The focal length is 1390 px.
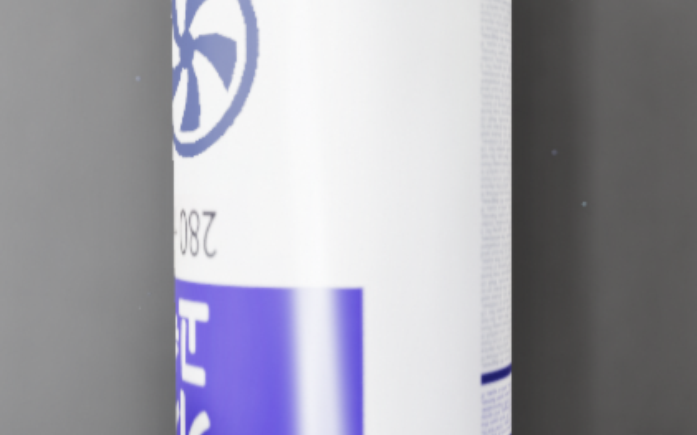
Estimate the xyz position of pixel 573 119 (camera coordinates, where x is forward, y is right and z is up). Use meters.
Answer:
(0.281, 0.045, 0.020)

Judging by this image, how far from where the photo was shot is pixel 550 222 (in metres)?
0.282

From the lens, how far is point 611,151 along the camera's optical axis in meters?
0.281

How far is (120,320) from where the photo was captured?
0.282 m

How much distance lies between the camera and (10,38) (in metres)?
0.279

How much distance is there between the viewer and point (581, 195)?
0.923 ft

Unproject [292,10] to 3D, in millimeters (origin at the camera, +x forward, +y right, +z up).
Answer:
(220, -9, 33)

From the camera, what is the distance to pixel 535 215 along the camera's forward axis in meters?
0.281

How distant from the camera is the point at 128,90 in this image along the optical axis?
28.0 centimetres

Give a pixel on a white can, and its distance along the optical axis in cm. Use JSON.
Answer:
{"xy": [335, 412], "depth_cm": 22.1}

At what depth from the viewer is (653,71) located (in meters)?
0.281
